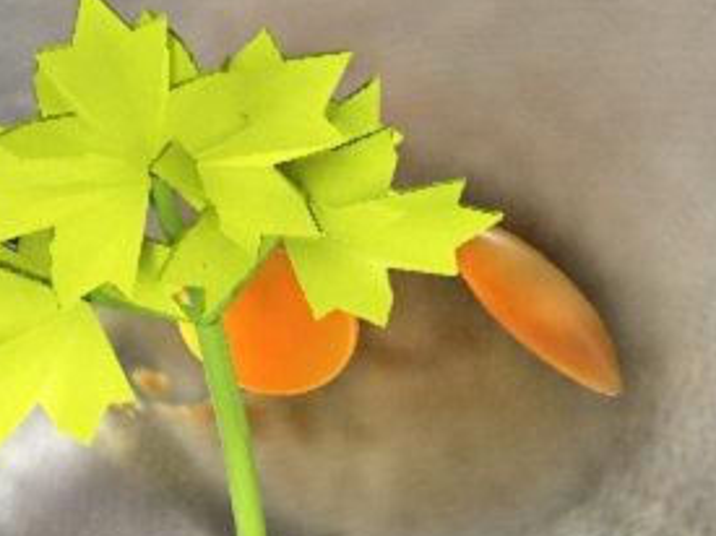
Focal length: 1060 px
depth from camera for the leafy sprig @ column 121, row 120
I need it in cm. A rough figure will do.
6

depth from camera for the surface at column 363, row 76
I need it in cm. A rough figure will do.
13

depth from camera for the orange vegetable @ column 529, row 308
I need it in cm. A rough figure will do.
15

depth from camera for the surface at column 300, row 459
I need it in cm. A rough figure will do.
18

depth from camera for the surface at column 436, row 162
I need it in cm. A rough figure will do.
15

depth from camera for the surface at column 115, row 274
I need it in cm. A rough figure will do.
6

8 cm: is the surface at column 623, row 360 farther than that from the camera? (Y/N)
Y

